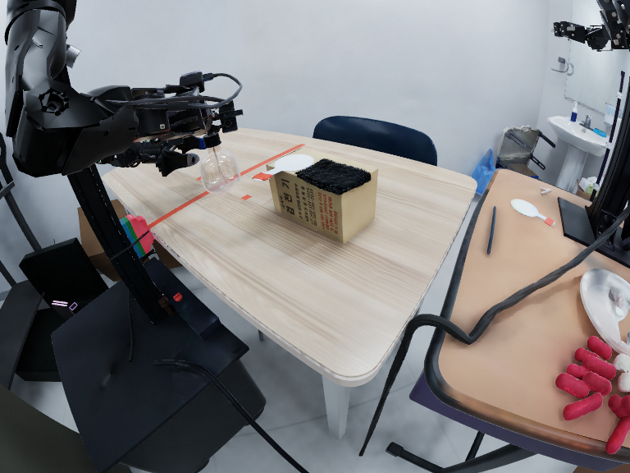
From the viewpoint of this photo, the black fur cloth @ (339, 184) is 393 millimeters away.
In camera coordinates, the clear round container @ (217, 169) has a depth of 581 millimeters.
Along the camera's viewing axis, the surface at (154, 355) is 530 millimeters out.
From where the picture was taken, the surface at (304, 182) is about 437 millimeters away.
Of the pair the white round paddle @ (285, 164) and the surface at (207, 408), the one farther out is the surface at (207, 408).
